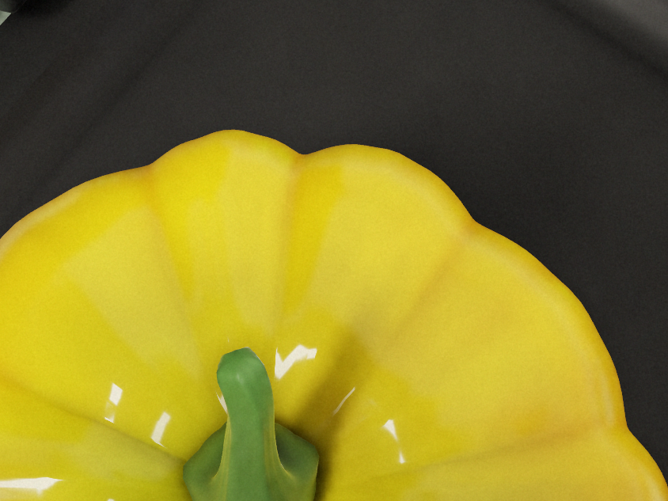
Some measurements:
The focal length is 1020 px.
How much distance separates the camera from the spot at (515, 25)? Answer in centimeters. ~19.2 centimeters
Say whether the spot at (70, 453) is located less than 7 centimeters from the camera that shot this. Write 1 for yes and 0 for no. 0
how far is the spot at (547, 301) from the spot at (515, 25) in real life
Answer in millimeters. ~106 millimeters
